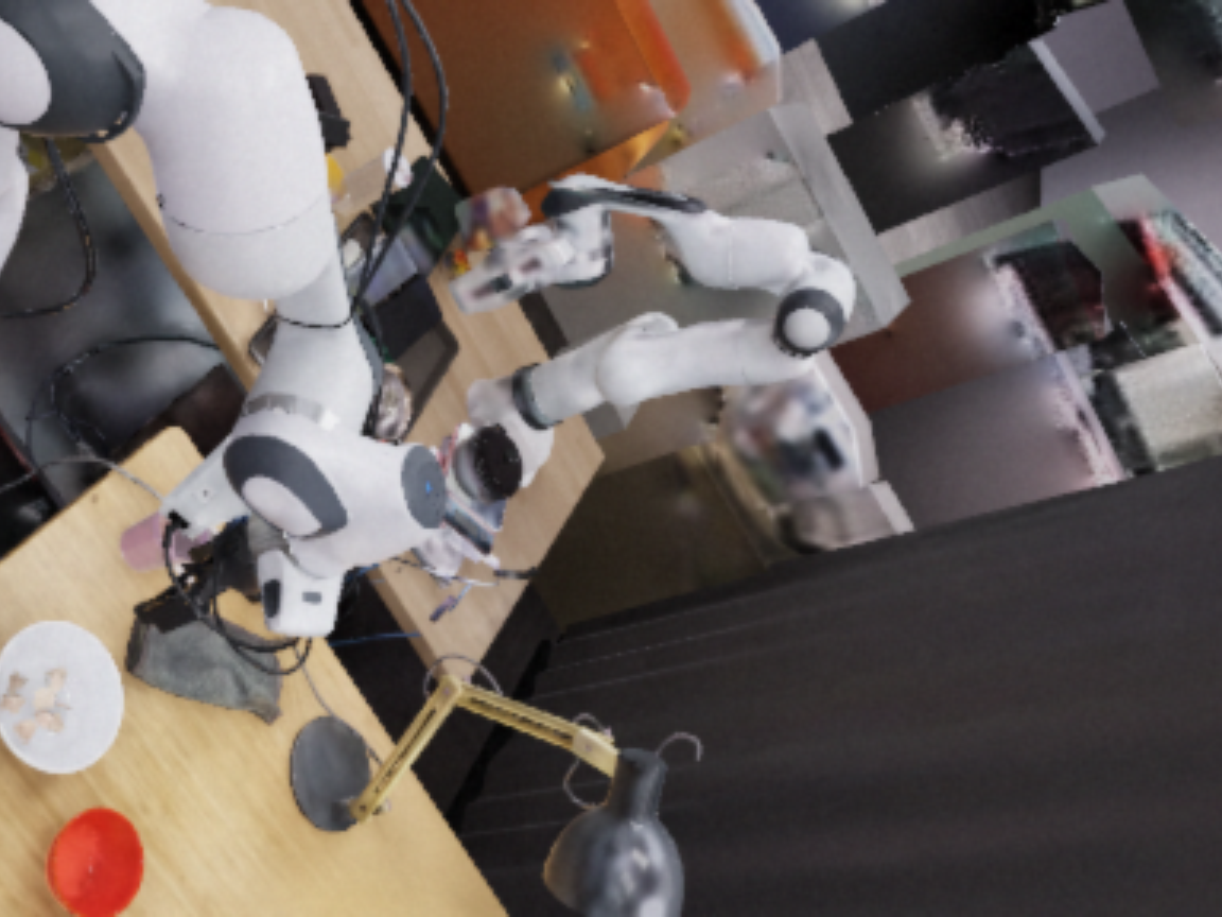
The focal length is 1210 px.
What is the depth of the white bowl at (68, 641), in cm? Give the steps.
Real size ≈ 15.6 cm
Opposite edges: (57, 621), (57, 773)
Size in pixels = 773 - 621 = 152 px
Depth = focal length · real size / size in pixels = 1210 · 15.6 / 152 = 124.2 cm
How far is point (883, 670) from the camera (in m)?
2.609
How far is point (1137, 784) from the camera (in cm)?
198.8
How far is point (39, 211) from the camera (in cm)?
244.9
